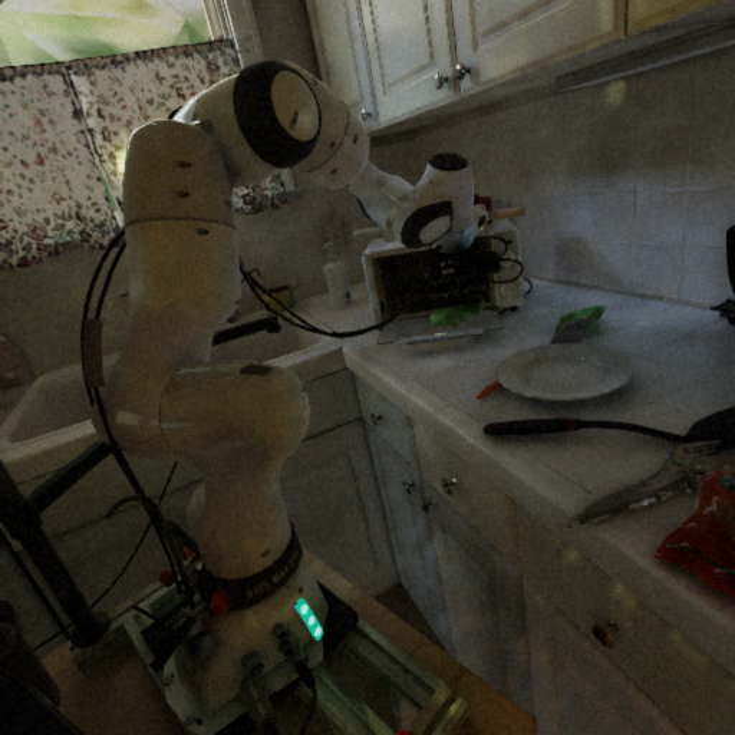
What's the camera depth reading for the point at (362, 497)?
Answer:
~131.7cm.
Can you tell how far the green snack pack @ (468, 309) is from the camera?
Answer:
~102.8cm.
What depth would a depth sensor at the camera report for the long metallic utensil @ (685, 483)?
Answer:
~51.9cm.
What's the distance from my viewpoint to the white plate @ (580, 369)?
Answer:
~79.2cm.
